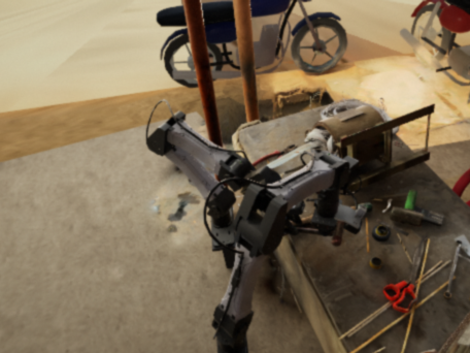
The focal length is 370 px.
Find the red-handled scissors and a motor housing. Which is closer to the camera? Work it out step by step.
Red-handled scissors: at (413, 276), depth ≈ 107.5 cm
Motor housing: at (370, 129), depth ≈ 118.3 cm
Comparison: 107.5 < 118.3
Closer to the camera: red-handled scissors
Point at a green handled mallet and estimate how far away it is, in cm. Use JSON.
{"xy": [400, 214], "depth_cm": 119.3}
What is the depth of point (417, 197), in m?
1.295
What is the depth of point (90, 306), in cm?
137.3
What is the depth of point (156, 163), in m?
1.894
